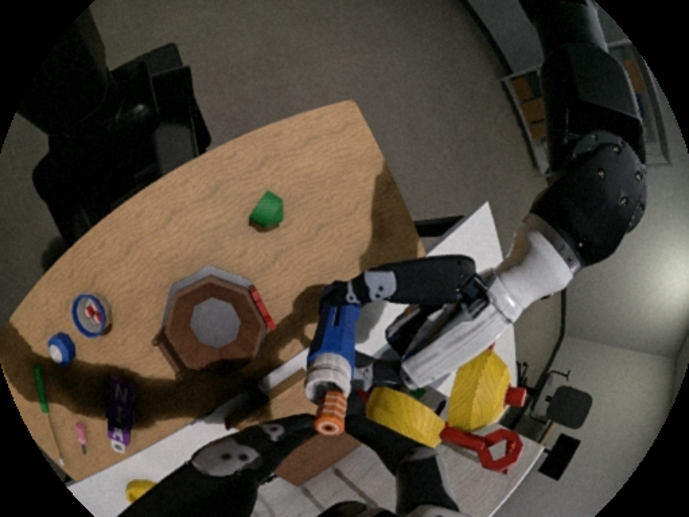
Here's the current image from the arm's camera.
Operator: Distance from the spot at (288, 201) to the cup at (81, 325)?
Robot: Roughly 29.8 centimetres.
Operator: Distance from the coil at (329, 423) to the purple lettered bar at (117, 399)?
Robot: Roughly 30.4 centimetres.
Operator: Distance from the brown octagonal holder at (217, 330) to the yellow rounded shell at (477, 405)?
Robot: Roughly 28.6 centimetres.
Operator: Distance from the spot at (168, 268) to the spot at (299, 475)?
Robot: Roughly 32.8 centimetres.
Operator: Distance from the spot at (486, 208) to the spot at (322, 187)?
Robot: Roughly 37.7 centimetres.
